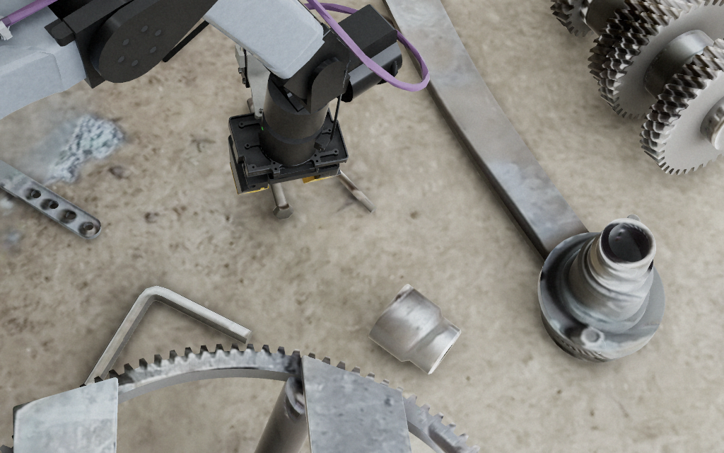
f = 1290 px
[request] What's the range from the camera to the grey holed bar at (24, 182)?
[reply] Approx. 4.3 feet
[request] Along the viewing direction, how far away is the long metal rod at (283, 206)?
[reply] Approx. 4.3 feet
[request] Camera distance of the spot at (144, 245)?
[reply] Approx. 4.2 feet
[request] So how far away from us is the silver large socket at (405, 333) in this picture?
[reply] Approx. 4.0 feet
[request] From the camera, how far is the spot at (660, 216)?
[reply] Approx. 4.5 feet
